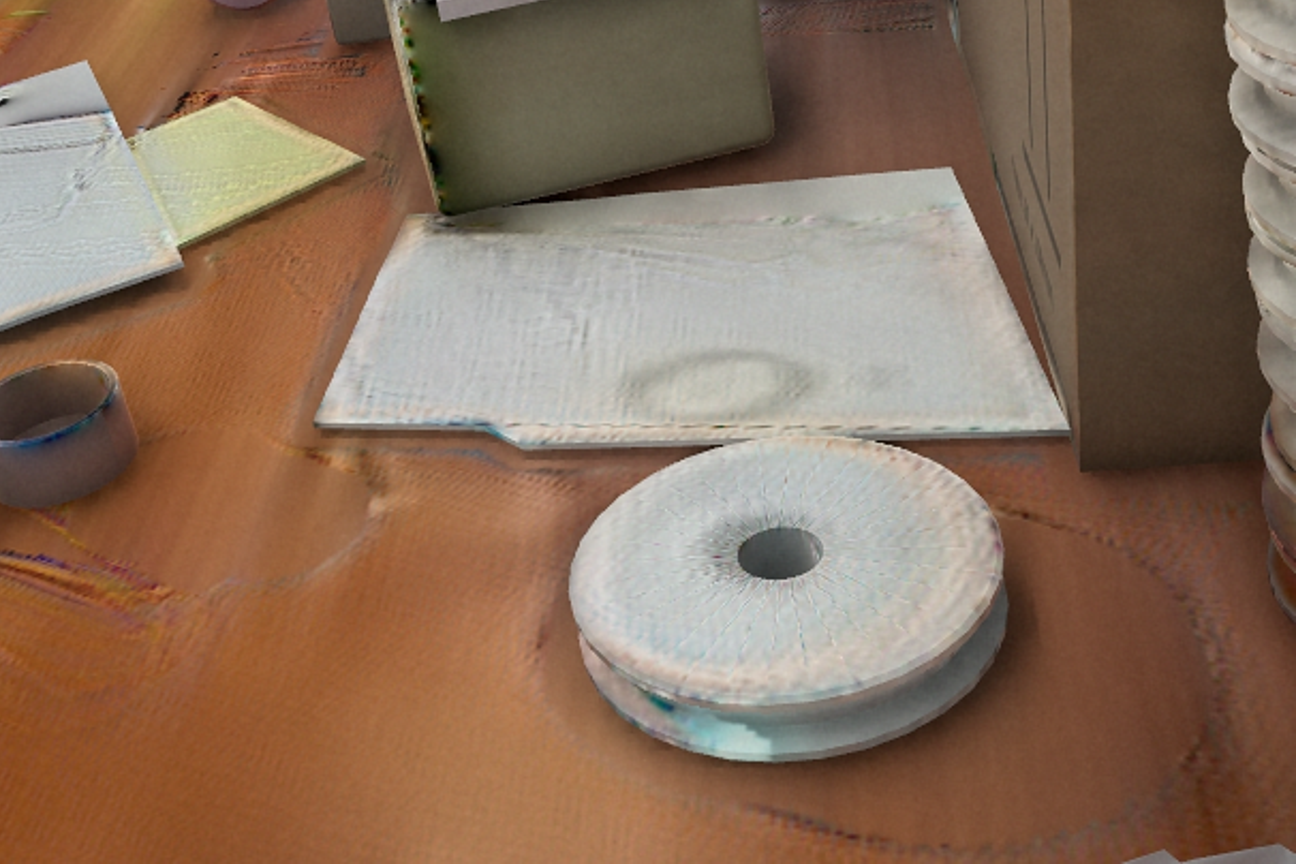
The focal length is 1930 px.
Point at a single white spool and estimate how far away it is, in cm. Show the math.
Position in the image: (751, 572)
Edge pixels: (571, 598), (1007, 598)
Size in pixels = 1007 - 571 = 436 px
Physical size ≈ 5.6 cm
Distance from the camera = focal length * physical size / size in pixels = 1930 * 5.6 / 436 = 24.8 cm
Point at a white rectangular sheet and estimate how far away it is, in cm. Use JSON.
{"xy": [71, 206], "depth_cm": 41.4}
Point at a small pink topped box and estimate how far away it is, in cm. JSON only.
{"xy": [604, 7], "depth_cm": 36.2}
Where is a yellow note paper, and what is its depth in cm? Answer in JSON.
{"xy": [210, 178], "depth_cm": 41.9}
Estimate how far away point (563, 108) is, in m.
0.370
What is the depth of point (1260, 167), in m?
0.221
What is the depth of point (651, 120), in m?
0.374
